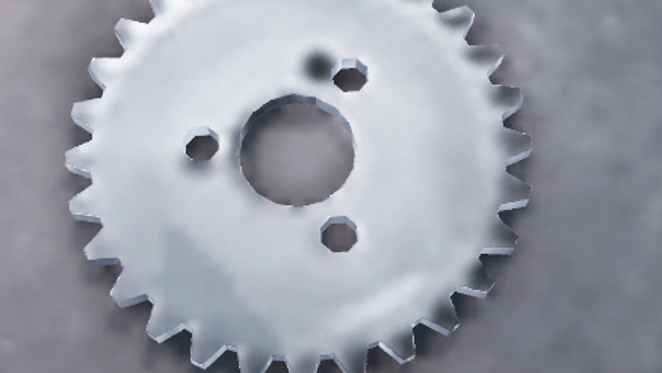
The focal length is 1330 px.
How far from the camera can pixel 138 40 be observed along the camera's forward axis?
183mm

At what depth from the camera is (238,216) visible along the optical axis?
6.94 inches

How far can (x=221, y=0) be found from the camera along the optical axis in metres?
0.185

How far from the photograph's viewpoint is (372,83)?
0.182m

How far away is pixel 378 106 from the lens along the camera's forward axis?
181 millimetres

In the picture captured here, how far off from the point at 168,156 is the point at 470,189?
41mm

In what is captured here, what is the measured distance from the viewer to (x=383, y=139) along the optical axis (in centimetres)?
17.9

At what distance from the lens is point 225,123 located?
0.590 feet

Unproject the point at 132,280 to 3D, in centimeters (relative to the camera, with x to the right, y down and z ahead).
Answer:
(-2.6, 1.2, 17.4)

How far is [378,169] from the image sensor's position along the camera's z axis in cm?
17.8

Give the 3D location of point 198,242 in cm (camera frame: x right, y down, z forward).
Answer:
(-1.8, 0.7, 17.5)

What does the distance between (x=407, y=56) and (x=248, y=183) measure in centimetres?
2.8

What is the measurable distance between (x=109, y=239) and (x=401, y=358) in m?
0.041

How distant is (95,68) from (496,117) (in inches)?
2.17
